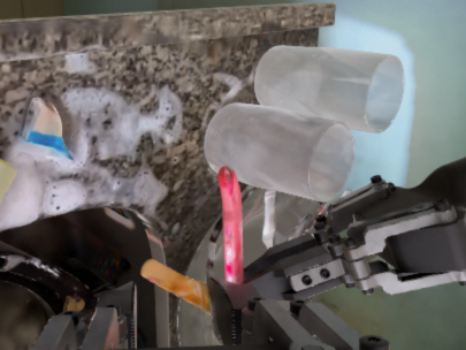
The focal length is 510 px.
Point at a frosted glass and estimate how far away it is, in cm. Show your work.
Pixel: (320, 162)
Opposite edges: (206, 133), (351, 166)
Size in pixels = √((351 − 206)² + (166 − 133)²) = 149 px
True size ≈ 12.7 cm
Distance from the camera = focal length × true size ÷ size in pixels = 510 × 12.7 ÷ 149 = 43.5 cm
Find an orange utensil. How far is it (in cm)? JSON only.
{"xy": [191, 294], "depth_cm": 45.1}
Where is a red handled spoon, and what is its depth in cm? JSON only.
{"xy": [230, 211], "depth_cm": 27.8}
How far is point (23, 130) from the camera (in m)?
0.341
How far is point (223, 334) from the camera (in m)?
0.188
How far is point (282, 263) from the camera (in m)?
0.278
